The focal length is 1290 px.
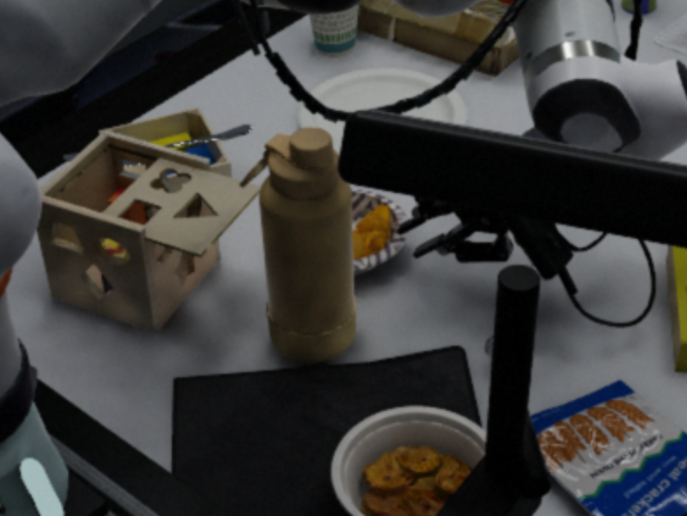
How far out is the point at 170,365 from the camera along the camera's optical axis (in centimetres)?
135.3

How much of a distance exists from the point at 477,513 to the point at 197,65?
9.192 feet

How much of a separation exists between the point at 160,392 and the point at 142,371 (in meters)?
0.038

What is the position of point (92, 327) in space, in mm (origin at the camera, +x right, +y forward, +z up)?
(-274, 1402, -75)

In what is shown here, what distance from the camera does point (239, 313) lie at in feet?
4.637

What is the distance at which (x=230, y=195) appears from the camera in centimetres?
136.1

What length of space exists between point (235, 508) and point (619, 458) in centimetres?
36.1

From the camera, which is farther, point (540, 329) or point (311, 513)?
point (540, 329)

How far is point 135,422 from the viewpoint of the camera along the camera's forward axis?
1292mm

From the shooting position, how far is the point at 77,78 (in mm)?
861

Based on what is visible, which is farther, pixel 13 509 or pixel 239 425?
pixel 239 425

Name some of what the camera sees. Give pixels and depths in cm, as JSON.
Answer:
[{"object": "tan water bottle", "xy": [295, 269], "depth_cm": 126.5}, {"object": "wooden shape sorter box", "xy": [167, 241], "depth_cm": 130.5}, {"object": "blue snack bag", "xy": [654, 471], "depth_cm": 118.7}]

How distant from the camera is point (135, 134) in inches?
63.26

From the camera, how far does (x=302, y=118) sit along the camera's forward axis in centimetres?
168.0

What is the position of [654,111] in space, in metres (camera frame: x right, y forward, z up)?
(0.292, 1.206, 0.137)

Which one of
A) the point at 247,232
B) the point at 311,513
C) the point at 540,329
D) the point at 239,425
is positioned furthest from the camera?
the point at 247,232

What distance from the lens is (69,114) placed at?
3.077m

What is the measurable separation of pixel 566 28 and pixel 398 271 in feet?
1.239
